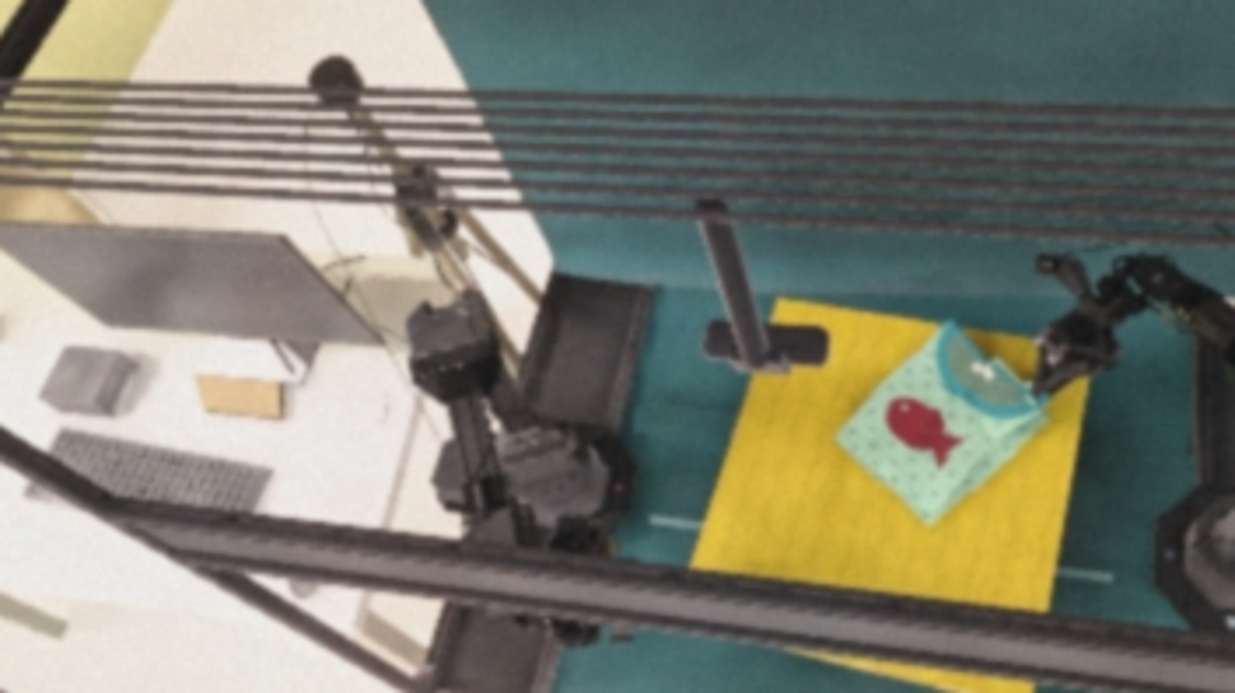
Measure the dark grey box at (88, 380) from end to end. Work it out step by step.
True size ≈ 13.3 cm
Edges: (56, 364), (125, 398)
Size in the image = √((125 - 56)² + (398 - 364)²) = 77 px
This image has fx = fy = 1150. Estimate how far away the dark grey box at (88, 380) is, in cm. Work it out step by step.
Depth = focal length × true size / size in the image = 1150 × 13.3 / 77 = 198.6 cm
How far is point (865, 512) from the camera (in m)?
1.535
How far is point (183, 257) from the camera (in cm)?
169.9
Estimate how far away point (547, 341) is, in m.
1.882
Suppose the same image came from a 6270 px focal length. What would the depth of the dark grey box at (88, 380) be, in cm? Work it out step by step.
Depth = focal length × true size / size in the image = 6270 × 13.3 / 77 = 1083.0 cm
